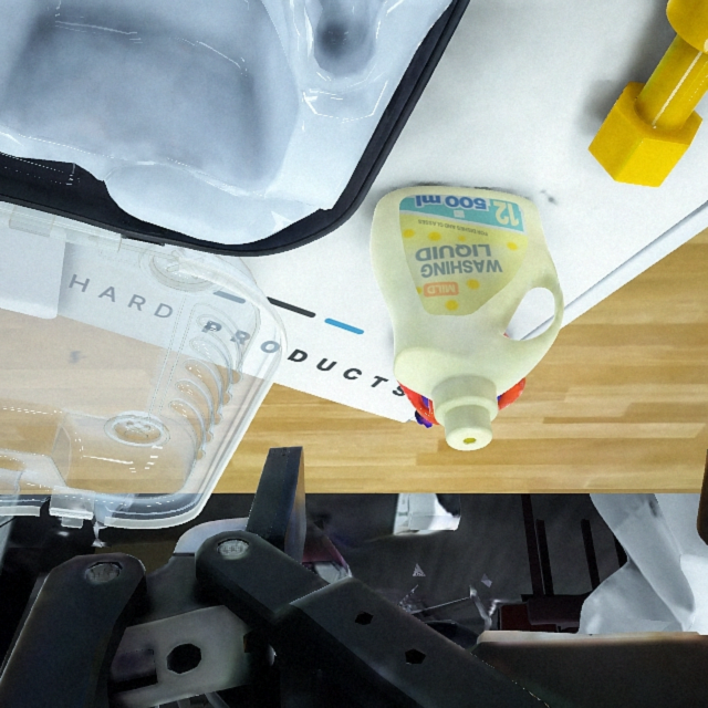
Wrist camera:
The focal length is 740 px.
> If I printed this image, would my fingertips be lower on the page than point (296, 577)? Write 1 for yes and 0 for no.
0.
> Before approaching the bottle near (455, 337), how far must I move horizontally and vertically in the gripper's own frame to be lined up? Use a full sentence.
It's 2 millimetres to the left and 14 millimetres up in the gripper's frame.
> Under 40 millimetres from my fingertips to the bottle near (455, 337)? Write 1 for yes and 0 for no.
0
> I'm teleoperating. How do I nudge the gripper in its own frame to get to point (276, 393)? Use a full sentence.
The gripper should go 96 millimetres to the left, 133 millimetres down and 399 millimetres forward.
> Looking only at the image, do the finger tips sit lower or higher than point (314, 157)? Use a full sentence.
The finger tips are lower in the image.
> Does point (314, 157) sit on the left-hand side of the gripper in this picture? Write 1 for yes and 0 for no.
1
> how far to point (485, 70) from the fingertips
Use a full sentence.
From the fingertips, the distance to point (485, 70) comes to 122 millimetres.
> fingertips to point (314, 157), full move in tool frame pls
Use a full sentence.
You'd move 42 millimetres to the left, 67 millimetres up and 31 millimetres forward.
